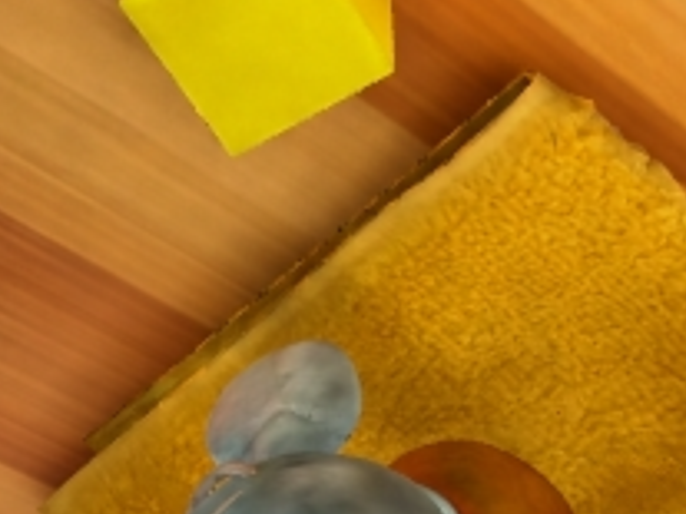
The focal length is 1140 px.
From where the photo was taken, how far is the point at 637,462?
0.718 ft

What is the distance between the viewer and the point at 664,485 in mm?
218

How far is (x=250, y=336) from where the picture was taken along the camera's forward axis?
22.3 cm

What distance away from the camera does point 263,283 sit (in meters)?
0.229

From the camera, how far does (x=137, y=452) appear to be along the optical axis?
0.239 metres

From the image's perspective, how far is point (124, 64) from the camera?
20.4 centimetres

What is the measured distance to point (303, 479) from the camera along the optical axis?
119 millimetres

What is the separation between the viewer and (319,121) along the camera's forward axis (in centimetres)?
20.9

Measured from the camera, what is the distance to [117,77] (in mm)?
205
